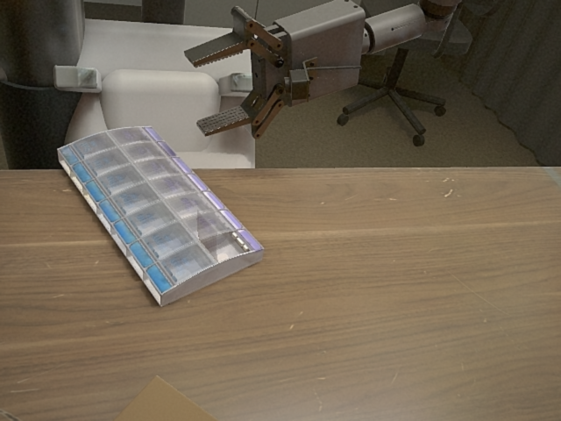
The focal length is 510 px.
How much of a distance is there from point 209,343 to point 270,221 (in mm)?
165

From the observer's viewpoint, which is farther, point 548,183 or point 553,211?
point 548,183

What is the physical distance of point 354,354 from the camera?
1.455 ft

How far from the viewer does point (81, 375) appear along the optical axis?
386 mm

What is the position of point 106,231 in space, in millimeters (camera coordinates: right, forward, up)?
(-169, 496, -20)

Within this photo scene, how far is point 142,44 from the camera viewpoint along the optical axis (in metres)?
0.79

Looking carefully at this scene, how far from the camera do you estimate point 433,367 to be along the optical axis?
1.473 feet

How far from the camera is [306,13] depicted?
1.808 feet

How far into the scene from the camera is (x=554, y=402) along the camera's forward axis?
1.461ft

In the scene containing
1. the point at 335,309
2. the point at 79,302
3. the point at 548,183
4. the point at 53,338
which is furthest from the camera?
the point at 548,183

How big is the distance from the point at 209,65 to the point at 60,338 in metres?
0.54

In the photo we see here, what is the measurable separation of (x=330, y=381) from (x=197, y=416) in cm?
14.5

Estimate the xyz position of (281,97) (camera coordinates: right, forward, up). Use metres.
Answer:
(0.002, 0.584, 0.129)

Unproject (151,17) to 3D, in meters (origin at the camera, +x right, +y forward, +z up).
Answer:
(-0.206, 0.811, 0.307)

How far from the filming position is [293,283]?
490 mm

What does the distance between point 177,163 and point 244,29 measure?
0.16 metres

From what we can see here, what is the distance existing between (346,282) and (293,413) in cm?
14.9

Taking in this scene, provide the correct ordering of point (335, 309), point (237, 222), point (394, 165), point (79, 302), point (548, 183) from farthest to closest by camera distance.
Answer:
point (394, 165) → point (548, 183) → point (237, 222) → point (335, 309) → point (79, 302)

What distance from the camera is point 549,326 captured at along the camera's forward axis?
1.672ft

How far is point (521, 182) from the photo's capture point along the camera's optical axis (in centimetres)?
69.5

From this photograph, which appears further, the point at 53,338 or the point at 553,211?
the point at 553,211

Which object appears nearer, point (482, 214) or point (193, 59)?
point (193, 59)

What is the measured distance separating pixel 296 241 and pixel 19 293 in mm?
261
